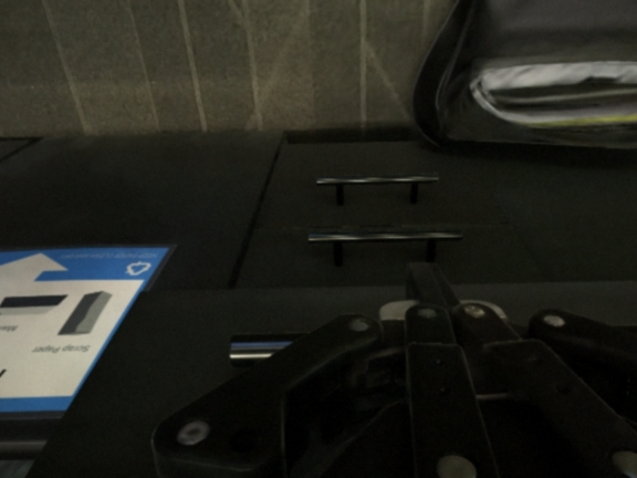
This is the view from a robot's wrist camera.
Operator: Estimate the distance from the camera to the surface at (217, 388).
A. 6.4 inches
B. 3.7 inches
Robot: B
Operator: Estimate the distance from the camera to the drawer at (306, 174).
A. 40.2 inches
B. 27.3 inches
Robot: B
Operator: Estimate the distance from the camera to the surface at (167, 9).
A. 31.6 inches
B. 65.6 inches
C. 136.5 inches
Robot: A
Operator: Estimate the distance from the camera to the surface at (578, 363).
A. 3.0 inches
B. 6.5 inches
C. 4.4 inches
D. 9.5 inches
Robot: C
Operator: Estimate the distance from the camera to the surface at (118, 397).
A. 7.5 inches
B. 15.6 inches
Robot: A
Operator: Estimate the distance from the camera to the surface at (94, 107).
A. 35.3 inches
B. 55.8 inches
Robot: A
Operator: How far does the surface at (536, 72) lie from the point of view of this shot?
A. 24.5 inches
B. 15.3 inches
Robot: A
